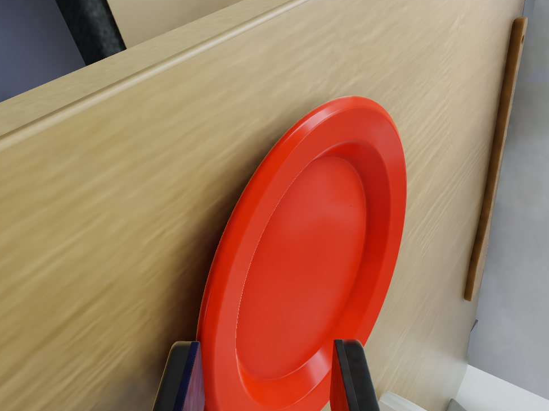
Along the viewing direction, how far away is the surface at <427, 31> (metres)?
About 0.208 metres.
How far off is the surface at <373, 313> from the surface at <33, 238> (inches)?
Looks like 6.6 inches.
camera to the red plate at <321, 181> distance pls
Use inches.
6.0 inches.
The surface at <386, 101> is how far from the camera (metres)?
About 0.190 metres from the camera.
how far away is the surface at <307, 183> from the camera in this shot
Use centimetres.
That's 14.6 centimetres.
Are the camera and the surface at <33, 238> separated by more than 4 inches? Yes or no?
No
